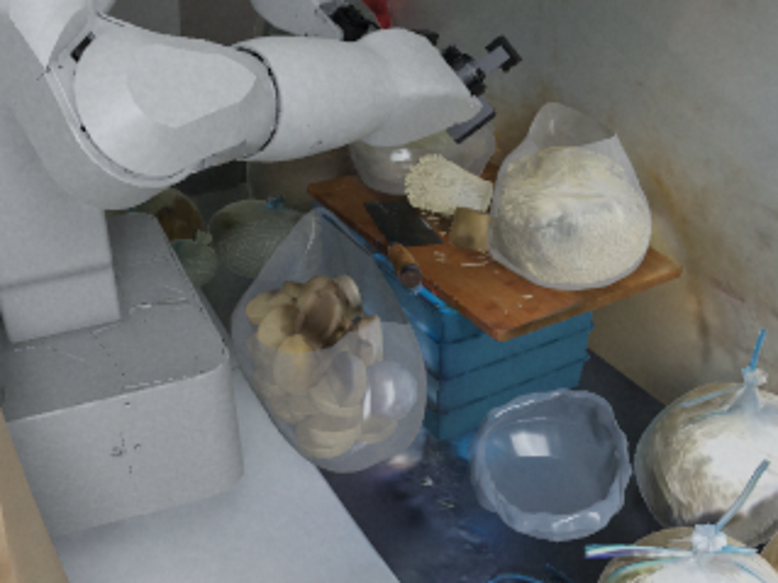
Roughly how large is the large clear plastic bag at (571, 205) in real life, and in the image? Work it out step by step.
True span ≈ 23.1 cm
Endpoints: (499, 169), (648, 243)
Span in the image = √((648 - 499)² + (243 - 169)²) = 166 px
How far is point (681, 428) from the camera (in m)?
0.873
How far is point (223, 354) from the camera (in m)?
0.837
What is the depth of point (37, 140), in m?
0.443
